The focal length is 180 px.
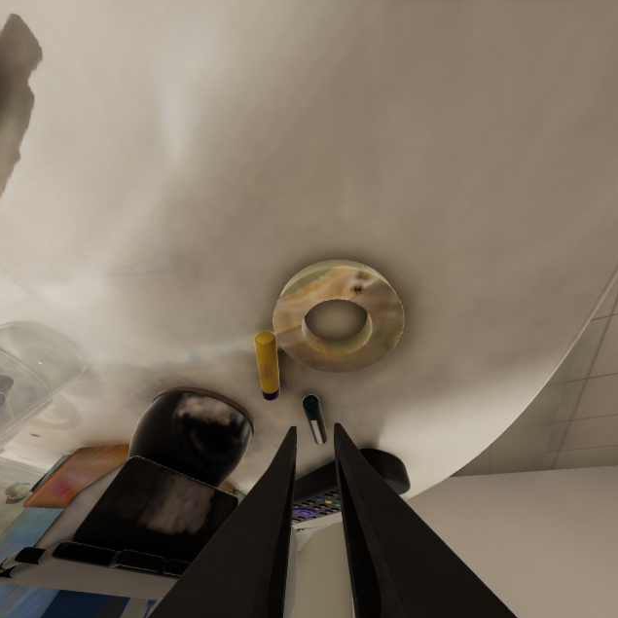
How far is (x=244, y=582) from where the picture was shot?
0.123 ft

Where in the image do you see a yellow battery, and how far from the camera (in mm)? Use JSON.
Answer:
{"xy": [261, 340], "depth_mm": 80}

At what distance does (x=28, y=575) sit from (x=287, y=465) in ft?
0.325

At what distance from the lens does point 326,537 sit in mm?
1204

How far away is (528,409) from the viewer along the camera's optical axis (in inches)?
47.14

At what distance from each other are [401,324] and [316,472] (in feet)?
0.539

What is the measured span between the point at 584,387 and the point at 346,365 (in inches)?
75.11

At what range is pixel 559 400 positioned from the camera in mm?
1133

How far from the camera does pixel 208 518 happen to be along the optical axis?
86 millimetres

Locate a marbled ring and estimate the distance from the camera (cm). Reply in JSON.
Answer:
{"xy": [308, 348], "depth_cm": 7.8}

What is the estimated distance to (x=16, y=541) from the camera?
0.398 ft

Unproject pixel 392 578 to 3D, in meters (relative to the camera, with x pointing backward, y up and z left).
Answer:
(-0.036, -0.053, -0.017)

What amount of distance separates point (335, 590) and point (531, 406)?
167.2cm

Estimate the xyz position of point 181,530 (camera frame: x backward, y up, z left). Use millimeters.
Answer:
(-77, -93, 54)

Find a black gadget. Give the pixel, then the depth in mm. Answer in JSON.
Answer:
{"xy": [99, 554], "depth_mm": 60}

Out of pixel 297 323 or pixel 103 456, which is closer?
pixel 297 323

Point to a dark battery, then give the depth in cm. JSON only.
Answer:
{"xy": [309, 401], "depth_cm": 10.3}

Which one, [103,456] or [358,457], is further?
[103,456]

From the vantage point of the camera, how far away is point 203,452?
9.7 cm

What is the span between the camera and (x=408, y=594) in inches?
1.34

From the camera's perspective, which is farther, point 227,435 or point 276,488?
point 227,435
